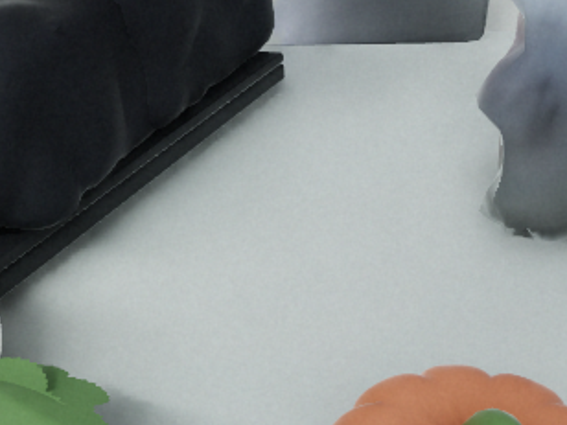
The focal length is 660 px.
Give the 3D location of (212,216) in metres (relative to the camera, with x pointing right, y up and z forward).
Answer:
(-0.031, -0.002, 0.289)

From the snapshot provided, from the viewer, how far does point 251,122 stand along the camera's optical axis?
1.214 feet

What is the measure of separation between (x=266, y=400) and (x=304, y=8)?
323 mm

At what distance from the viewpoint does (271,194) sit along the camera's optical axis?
11.85 inches

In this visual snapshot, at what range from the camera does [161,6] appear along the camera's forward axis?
0.294 meters

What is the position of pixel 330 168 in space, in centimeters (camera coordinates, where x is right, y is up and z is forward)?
(2.0, 1.9, 31.7)

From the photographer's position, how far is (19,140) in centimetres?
23.0

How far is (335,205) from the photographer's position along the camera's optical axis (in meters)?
0.288

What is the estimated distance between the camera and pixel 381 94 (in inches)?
15.10

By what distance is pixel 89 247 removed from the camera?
0.902ft

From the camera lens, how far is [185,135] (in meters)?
0.330

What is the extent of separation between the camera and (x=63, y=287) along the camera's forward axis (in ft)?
0.823

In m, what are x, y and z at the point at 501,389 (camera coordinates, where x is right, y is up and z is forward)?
(0.043, -0.036, 0.139)
